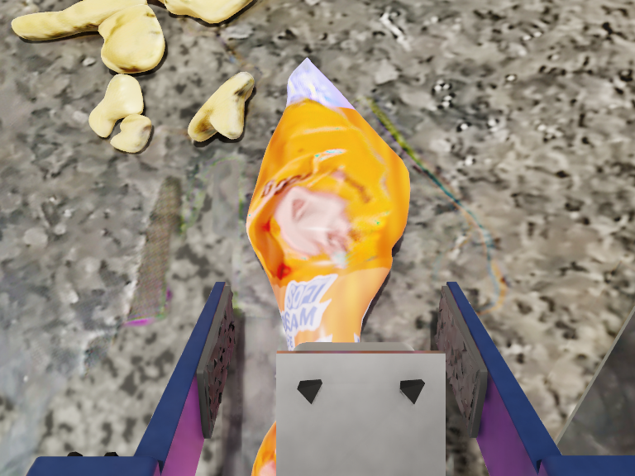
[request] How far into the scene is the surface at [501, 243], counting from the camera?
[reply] About 23.2 centimetres
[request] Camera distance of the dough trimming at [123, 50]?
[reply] About 24.9 centimetres
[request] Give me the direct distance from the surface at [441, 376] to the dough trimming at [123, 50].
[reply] About 22.9 centimetres
